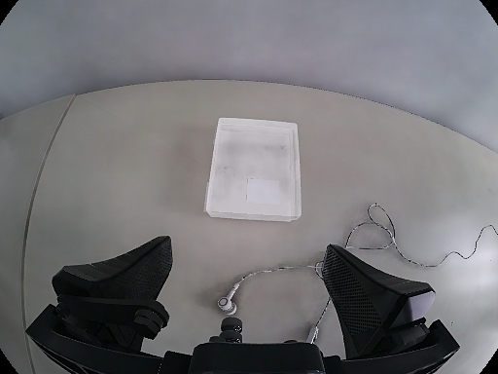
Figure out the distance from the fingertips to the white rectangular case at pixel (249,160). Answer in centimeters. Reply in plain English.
Close to 10.8 centimeters.

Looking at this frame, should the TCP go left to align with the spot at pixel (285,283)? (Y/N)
N

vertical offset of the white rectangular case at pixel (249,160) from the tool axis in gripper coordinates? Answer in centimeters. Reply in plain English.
The TCP, moving up or down in the tool frame to center on the white rectangular case at pixel (249,160), needs to go 4.3 centimeters up.

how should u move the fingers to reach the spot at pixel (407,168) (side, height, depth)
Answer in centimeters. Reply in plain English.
The fingertips need to go 23.6 centimeters to the right, 3.5 centimeters up and 13.9 centimeters forward.

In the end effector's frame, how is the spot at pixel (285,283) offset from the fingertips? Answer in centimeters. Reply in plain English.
Measured from the fingertips in gripper coordinates, the spot at pixel (285,283) lies 3.7 centimeters to the right, 7.3 centimeters down and 5.3 centimeters forward.

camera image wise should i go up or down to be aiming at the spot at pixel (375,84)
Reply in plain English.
Needs to go up.

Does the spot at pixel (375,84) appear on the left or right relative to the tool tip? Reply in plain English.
Should be right.

